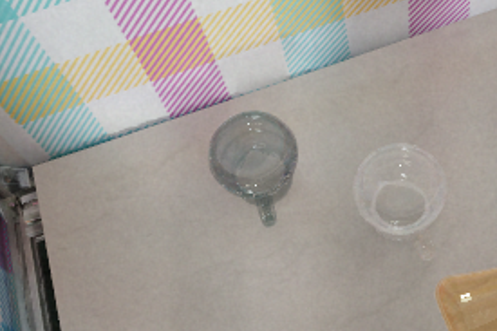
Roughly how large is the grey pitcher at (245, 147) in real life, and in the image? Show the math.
Real span ~ 12.2 cm
Endpoints: (220, 124), (289, 187)
Span in pixels = sqrt((289 - 220)**2 + (187 - 124)**2) = 93 px
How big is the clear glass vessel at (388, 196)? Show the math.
Real span ~ 10.4 cm
Endpoints: (352, 189), (442, 207)
Span in pixels = sqrt((442 - 352)**2 + (207 - 189)**2) = 92 px
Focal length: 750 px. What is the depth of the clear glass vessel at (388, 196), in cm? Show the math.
Distance = focal length * real span / span in pixels = 750 * 10.4 / 92 = 84.8 cm
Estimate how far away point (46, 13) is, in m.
0.804
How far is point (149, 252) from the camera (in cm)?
95.1
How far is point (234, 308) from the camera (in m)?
0.912
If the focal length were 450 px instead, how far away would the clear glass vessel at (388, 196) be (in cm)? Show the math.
Distance = focal length * real span / span in pixels = 450 * 10.4 / 92 = 50.9 cm
